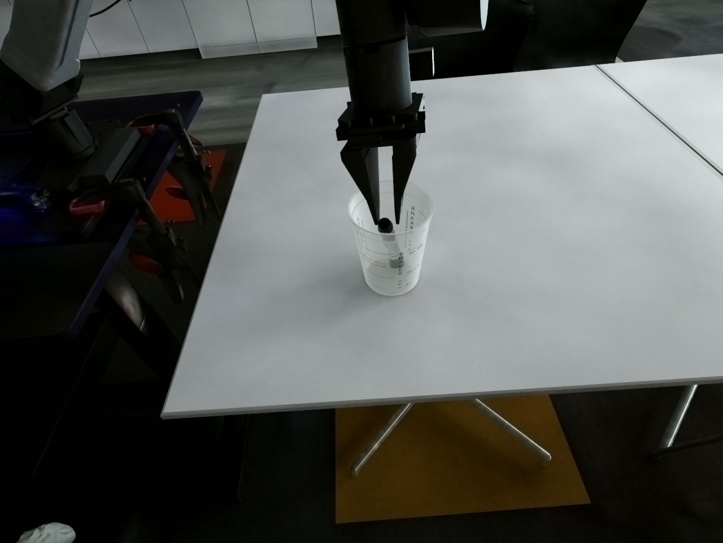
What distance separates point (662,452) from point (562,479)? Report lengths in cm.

Just about 24.4 cm.

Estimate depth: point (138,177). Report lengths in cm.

Close to 61.4 cm.

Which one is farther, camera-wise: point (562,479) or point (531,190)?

It would be point (562,479).

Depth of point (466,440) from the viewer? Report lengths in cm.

106.1 cm.

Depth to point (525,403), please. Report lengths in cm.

I'd say 111.9 cm.

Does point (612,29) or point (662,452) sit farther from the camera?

Point (612,29) is the more distant one.

